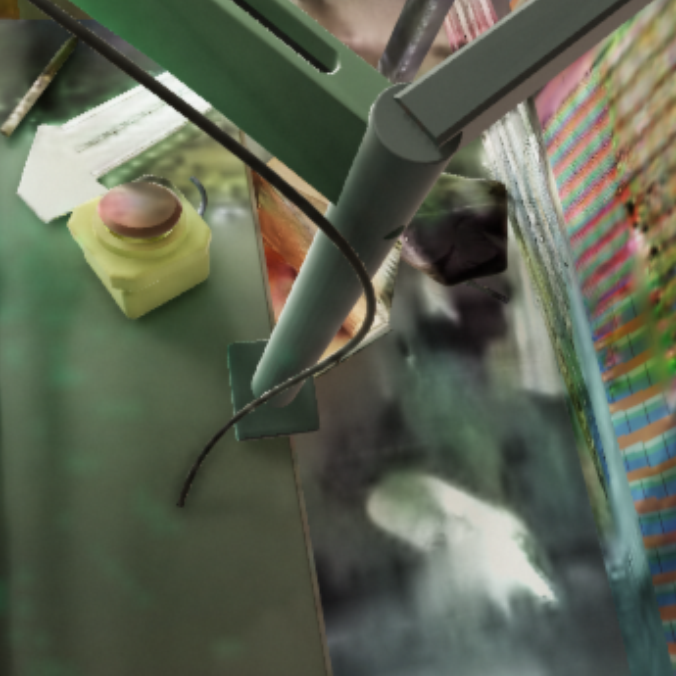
Operator: Is the emergency stop button at x=140, y=257 at less than 44 in from the camera?
A: Yes B: No
Robot: A
Operator: What distance separates the point at x=437, y=255 from the camera?
A: 97.8 in B: 28.5 in C: 52.8 in D: 181.0 in
Robot: C
Operator: Of the point at x=475, y=44 and the point at x=345, y=304, which sits deeper in the scene?
A: the point at x=345, y=304 B: the point at x=475, y=44
Robot: A
Operator: What's the range from the camera to the point at x=224, y=16?
A: 9.9 in B: 15.3 in C: 6.5 in D: 4.2 in
Robot: A
Operator: In this photo, does the point at x=324, y=38 lie less than 4 in from the point the shot was taken from?
A: No B: Yes
Robot: A
Operator: How far away does the point at x=347, y=130 sit from the point where this was shot?
A: 5.7 in B: 10.1 in
Robot: B
Operator: From this vantage point, how far off is the point at x=594, y=18?
A: 10.2 in B: 19.1 in
Robot: A
